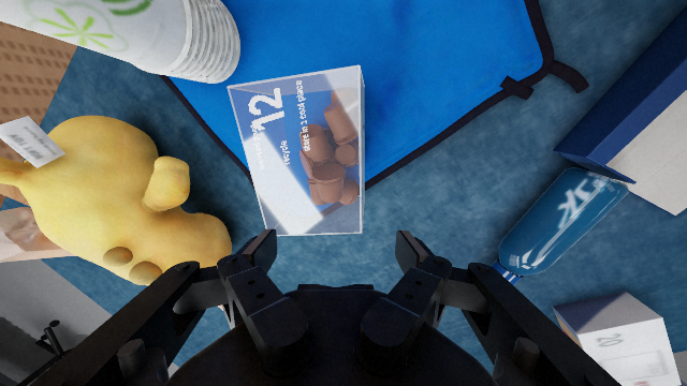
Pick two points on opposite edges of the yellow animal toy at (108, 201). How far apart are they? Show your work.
Real size ≈ 13.1 cm
Endpoints: (81, 257), (144, 132)
Size in pixels = √((144 - 81)² + (257 - 132)²) = 140 px
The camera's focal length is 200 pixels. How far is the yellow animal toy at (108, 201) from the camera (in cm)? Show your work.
Depth = focal length · real size / size in pixels = 200 · 13.1 / 140 = 18.7 cm
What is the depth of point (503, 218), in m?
0.22
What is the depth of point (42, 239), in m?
0.28
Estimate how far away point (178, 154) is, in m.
0.25
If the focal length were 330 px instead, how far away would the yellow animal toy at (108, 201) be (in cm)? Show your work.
Depth = focal length · real size / size in pixels = 330 · 13.1 / 140 = 30.9 cm
